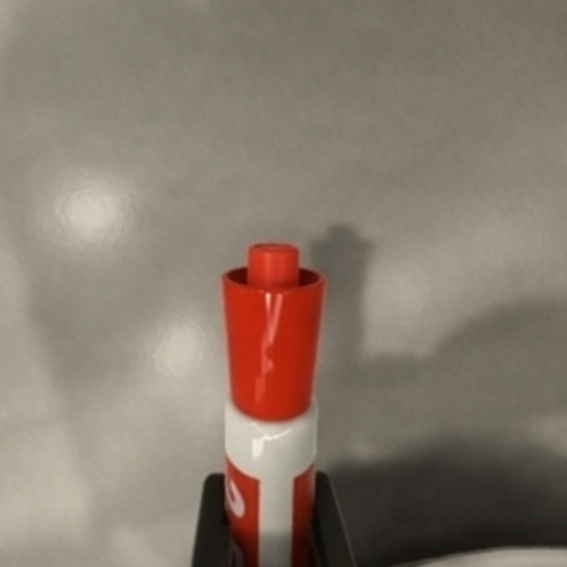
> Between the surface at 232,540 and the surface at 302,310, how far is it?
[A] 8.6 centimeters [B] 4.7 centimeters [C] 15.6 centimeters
[B]
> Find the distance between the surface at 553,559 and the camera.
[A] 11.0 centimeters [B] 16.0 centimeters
[A]
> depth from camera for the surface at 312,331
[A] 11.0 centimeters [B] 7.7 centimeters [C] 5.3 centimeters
[C]
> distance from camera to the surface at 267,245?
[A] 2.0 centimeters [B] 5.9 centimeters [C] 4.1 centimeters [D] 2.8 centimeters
[B]
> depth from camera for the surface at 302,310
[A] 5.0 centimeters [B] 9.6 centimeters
[A]
